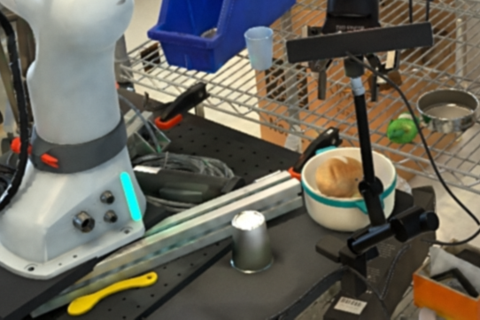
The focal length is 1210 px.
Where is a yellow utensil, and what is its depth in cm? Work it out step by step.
Position in the image: (80, 308)
Opposite edges: (68, 311), (155, 273)
Span in pixels = √((155 - 68)² + (311 - 273)²) = 95 px
Physical span ≈ 12.3 cm
Depth = focal length × physical span / span in pixels = 1210 × 12.3 / 95 = 156.7 cm
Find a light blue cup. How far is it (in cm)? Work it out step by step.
Position in the image: (259, 61)
Opposite edges: (258, 26), (258, 70)
Span in pixels = 70 - 26 = 44 px
Physical span ≈ 7.8 cm
Depth = focal length × physical span / span in pixels = 1210 × 7.8 / 44 = 214.5 cm
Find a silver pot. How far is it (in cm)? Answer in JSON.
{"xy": [433, 111], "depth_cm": 194.6}
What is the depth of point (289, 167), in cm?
176.2
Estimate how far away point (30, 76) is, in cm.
149.6
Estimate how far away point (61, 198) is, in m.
1.513
